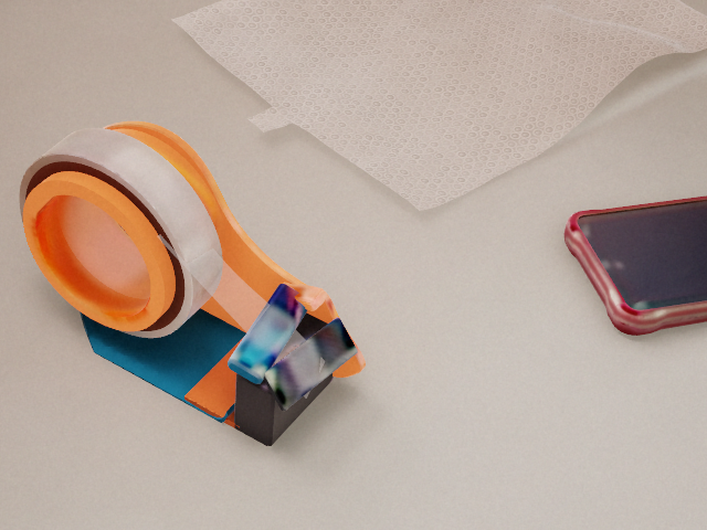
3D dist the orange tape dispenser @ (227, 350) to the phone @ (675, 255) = 22.5 cm.
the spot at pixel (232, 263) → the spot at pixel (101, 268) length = 6.3 cm.
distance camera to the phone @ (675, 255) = 84.8 cm.
